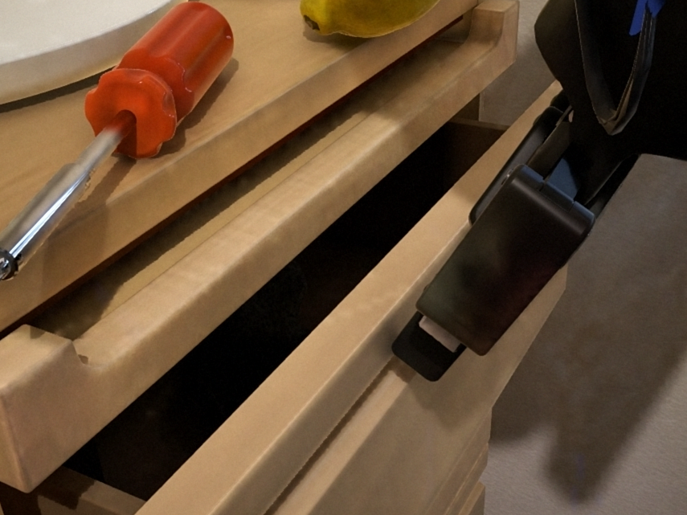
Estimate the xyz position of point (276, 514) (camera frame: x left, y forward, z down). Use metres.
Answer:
(0.022, 0.297, 0.084)

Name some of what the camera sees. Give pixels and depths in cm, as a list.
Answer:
- red screwdriver [151,86]: 28.7 cm

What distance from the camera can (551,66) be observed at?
27.5cm

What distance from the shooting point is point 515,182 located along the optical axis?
0.835ft

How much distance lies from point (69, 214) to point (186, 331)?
0.053 m

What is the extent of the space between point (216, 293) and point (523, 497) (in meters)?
0.608

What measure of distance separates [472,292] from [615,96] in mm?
70

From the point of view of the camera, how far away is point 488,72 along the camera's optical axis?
49.4 centimetres

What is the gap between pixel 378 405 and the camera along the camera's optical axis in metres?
0.348

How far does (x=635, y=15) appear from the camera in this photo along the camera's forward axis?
20.9 cm

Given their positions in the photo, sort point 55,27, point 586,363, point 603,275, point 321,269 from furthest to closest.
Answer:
point 586,363 > point 603,275 > point 321,269 > point 55,27

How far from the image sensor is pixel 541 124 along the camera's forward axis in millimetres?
300

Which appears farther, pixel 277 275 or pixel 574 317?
pixel 574 317

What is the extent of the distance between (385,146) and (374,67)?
0.043m

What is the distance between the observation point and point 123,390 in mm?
270

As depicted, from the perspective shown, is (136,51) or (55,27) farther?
(55,27)

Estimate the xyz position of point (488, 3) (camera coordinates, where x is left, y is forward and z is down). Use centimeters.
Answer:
(-8.0, 50.9, -14.1)

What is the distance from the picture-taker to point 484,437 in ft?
2.171
